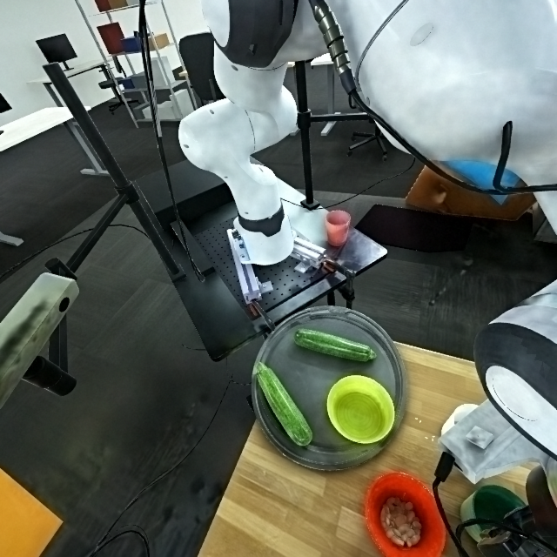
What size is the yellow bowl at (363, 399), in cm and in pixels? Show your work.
Real span ≈ 12.1 cm
Edges: (327, 409), (394, 409)
Span in the image = 394 − 327 = 67 px
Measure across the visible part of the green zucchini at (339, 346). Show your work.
Real span ≈ 18.8 cm
Edges: (293, 335), (375, 356)
Span in the image = √((375 − 293)² + (356 − 335)²) = 85 px
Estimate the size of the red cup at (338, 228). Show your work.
Real span ≈ 11.1 cm
Edges: (338, 210), (338, 246)
Span in the image = 246 − 210 = 36 px
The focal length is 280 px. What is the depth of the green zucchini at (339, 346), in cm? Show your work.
Depth = focal length × real span ÷ span in the image = 280 × 18.8 ÷ 85 = 61.9 cm
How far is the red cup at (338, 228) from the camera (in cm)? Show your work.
Depth = focal length × real span ÷ span in the image = 280 × 11.1 ÷ 36 = 86.3 cm
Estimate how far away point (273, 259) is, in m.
0.762
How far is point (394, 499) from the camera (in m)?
0.458
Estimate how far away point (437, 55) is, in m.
0.156
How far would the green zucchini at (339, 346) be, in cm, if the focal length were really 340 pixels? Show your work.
Depth = focal length × real span ÷ span in the image = 340 × 18.8 ÷ 85 = 75.2 cm
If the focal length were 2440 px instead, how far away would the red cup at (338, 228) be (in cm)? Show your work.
Depth = focal length × real span ÷ span in the image = 2440 × 11.1 ÷ 36 = 752.3 cm
